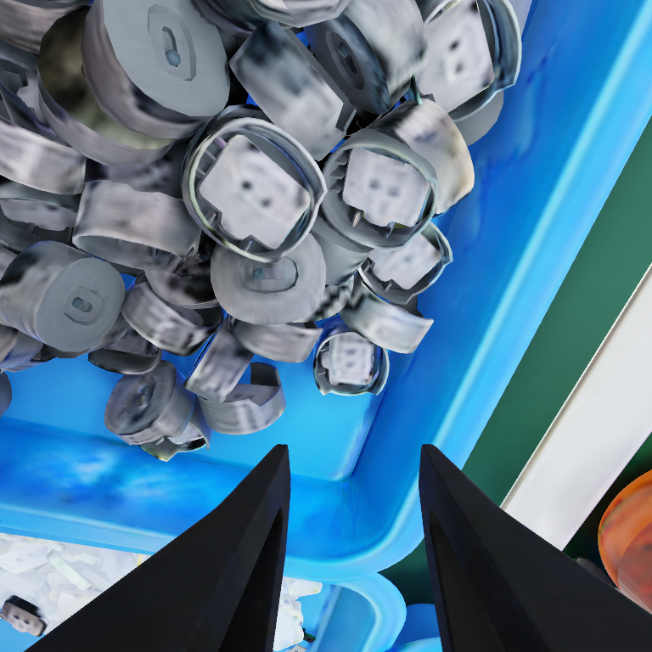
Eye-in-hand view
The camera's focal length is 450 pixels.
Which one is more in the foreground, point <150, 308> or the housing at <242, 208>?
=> The housing at <242, 208>
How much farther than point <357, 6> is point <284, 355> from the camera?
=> Approximately 4.8 cm
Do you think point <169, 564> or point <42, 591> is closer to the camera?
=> Point <169, 564>
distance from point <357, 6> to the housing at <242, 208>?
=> Approximately 4.4 cm
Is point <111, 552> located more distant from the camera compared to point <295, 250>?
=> Yes
